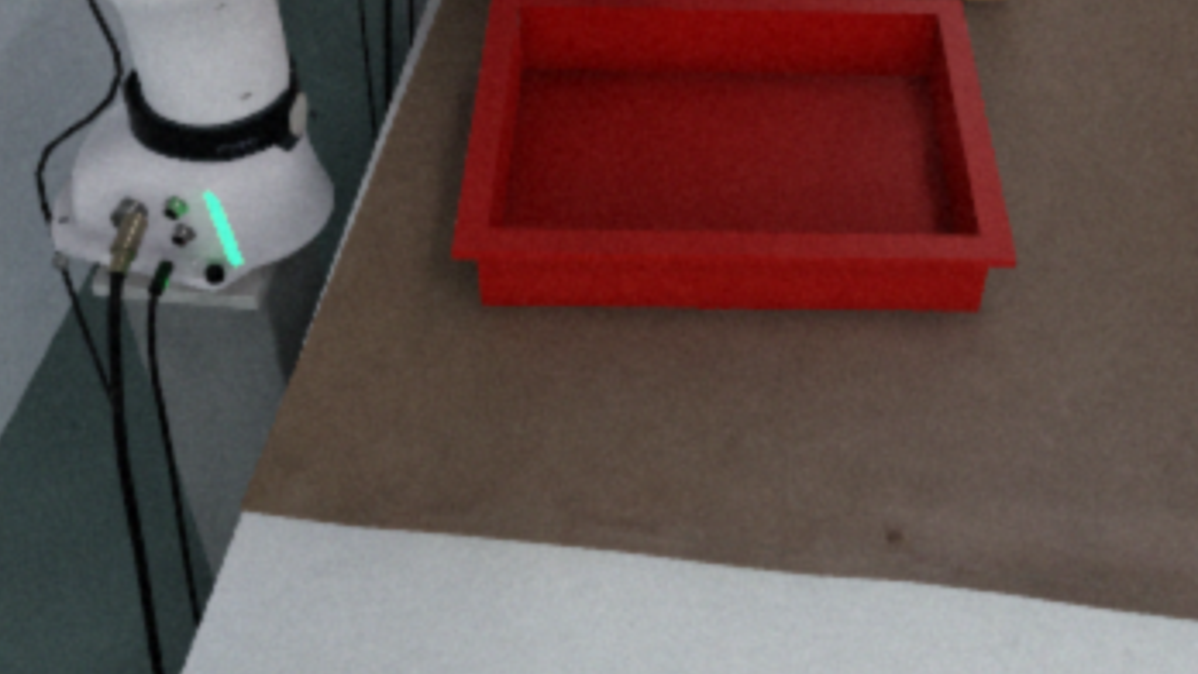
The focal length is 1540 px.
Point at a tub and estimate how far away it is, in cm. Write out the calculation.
Position in the image: (772, 132)
Edge pixels: (468, 146), (994, 154)
Size in the image = sqrt((994 - 468)^2 + (154 - 146)^2) = 526 px
Physical size: about 38.2 cm
Distance from the camera = focal length * physical size / size in the image = 1540 * 38.2 / 526 = 111.8 cm
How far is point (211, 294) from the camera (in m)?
1.234
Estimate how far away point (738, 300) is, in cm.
108.7
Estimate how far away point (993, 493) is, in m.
0.978
